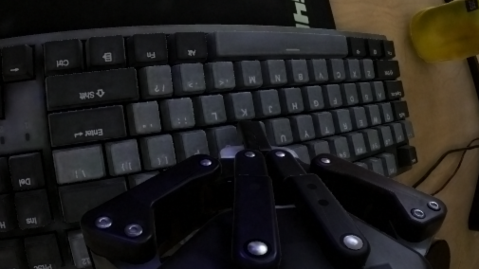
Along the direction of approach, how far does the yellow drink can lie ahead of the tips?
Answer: 3.5 inches.
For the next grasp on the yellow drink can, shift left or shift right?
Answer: Right.
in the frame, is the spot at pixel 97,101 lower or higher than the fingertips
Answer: Higher.
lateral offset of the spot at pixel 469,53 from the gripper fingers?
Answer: Right 11.1 inches.
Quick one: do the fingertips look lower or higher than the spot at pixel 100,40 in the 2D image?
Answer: Lower.
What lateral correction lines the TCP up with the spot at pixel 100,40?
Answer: Left 3.1 inches.
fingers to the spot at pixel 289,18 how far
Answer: 4.8 inches.
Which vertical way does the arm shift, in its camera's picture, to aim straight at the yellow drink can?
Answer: Up.
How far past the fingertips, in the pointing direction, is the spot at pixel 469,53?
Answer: 4.4 inches.
